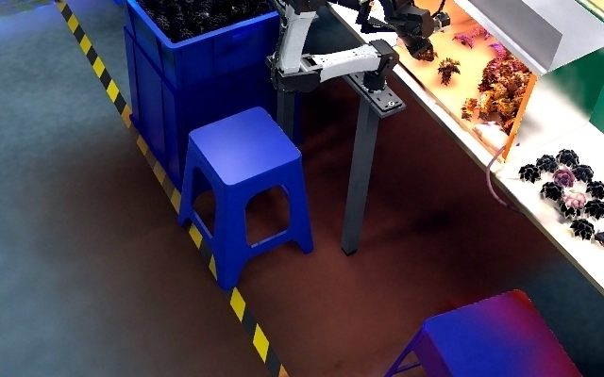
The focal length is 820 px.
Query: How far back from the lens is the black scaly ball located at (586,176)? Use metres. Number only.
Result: 2.13
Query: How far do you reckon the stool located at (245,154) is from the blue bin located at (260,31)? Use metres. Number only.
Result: 0.47
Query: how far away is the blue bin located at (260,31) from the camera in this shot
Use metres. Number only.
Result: 2.76
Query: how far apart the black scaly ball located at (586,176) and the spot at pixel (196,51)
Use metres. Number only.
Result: 1.28
